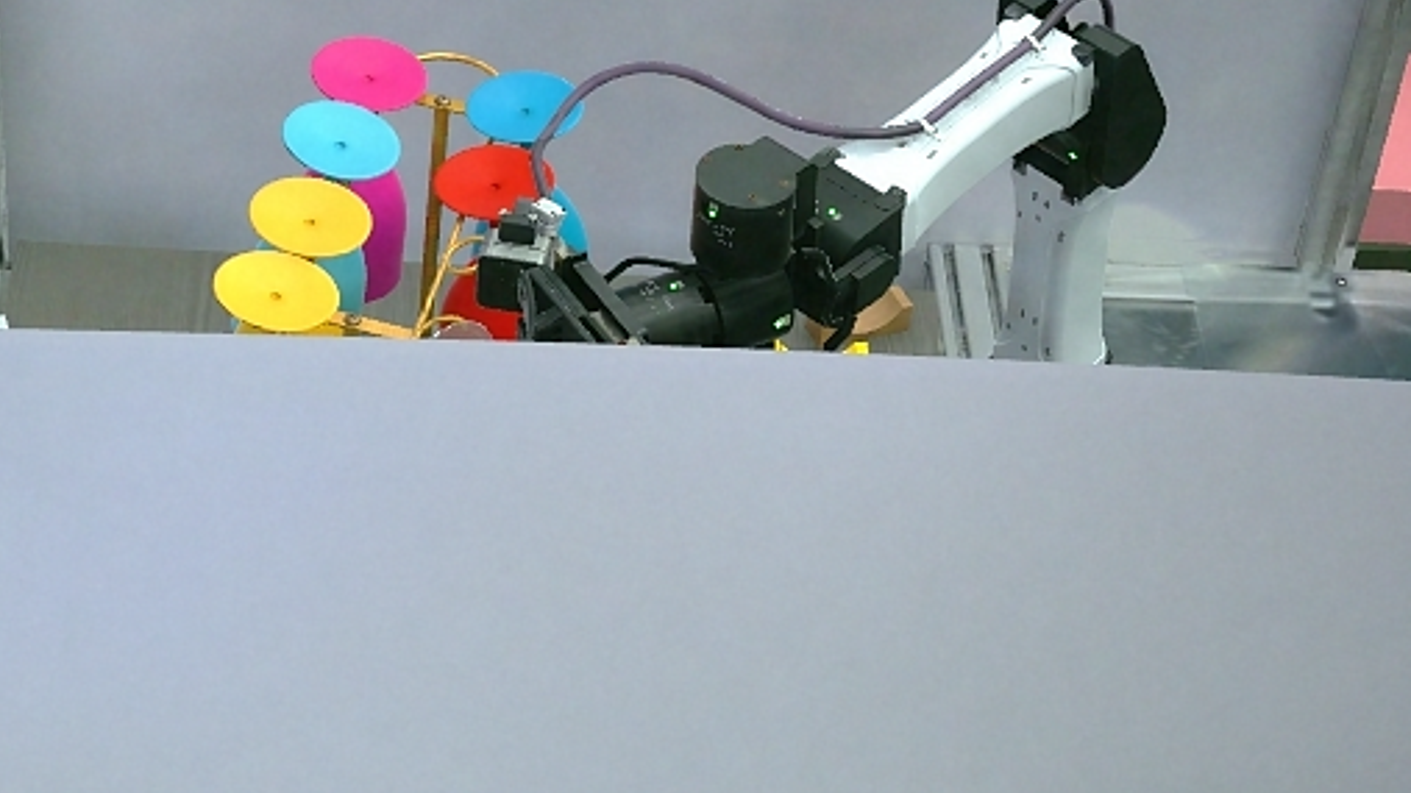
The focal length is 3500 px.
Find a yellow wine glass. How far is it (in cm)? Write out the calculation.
Pixel: (288, 226)
Edges: (253, 196), (367, 239)
Span in the image = √((367 - 253)² + (239 - 196)²) = 122 px
Physical span ≈ 7.6 cm
Distance = focal length × physical span / span in the image = 3500 × 7.6 / 122 = 218.0 cm
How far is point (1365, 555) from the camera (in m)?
1.241
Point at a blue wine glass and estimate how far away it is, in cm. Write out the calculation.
Pixel: (313, 129)
Edges: (286, 114), (391, 167)
Span in the image = √((391 - 286)² + (167 - 114)²) = 118 px
Physical span ≈ 7.6 cm
Distance = focal length × physical span / span in the image = 3500 × 7.6 / 118 = 225.4 cm
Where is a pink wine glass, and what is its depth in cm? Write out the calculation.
Pixel: (388, 79)
Edges: (315, 57), (425, 89)
Span in the image = √((425 - 315)² + (89 - 57)²) = 115 px
Physical span ≈ 7.5 cm
Distance = focal length × physical span / span in the image = 3500 × 7.5 / 115 = 228.3 cm
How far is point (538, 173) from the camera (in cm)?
204.6
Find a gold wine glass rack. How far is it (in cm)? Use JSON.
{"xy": [363, 326], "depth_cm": 209.0}
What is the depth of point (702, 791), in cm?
131.9
